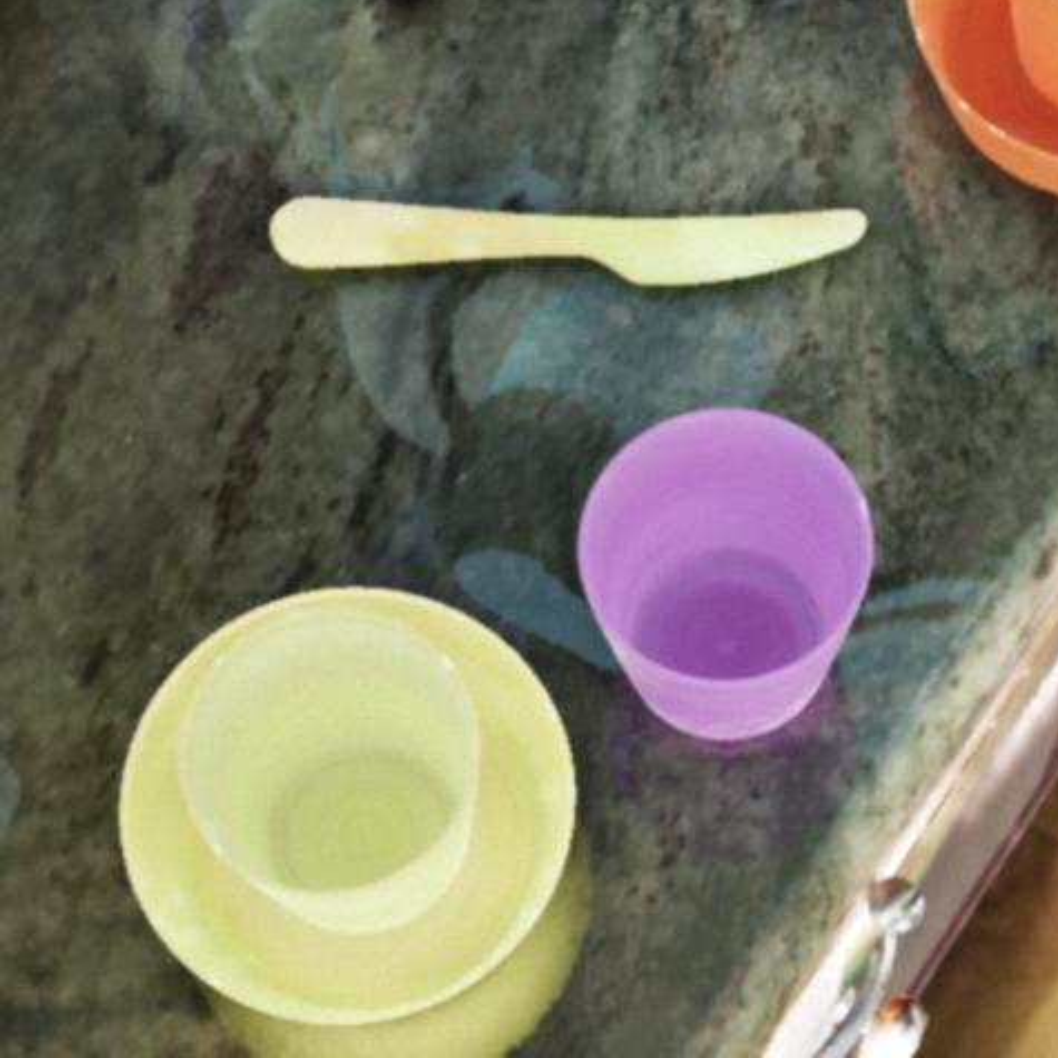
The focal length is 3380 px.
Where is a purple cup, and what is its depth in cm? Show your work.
Position in the image: (709, 526)
Opposite edges: (648, 703), (789, 421)
Size in pixels = √((789 - 648)² + (703 - 421)²) = 315 px
Physical size ≈ 8.6 cm
Depth = focal length × physical size / size in pixels = 3380 × 8.6 / 315 = 92.3 cm
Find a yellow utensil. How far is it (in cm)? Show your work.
Position in the image: (635, 250)
Opposite edges: (272, 236), (843, 249)
Size in pixels = √((843 - 272)² + (249 - 236)²) = 571 px
Physical size ≈ 16.8 cm
Depth = focal length × physical size / size in pixels = 3380 × 16.8 / 571 = 99.4 cm
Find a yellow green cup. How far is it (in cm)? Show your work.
Position in the image: (310, 702)
Opposite edges: (207, 672), (467, 846)
Size in pixels = √((467 - 207)² + (846 - 672)²) = 313 px
Physical size ≈ 8.0 cm
Depth = focal length × physical size / size in pixels = 3380 × 8.0 / 313 = 86.4 cm
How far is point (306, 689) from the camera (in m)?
0.903
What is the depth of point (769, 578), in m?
0.957
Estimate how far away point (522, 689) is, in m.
0.910
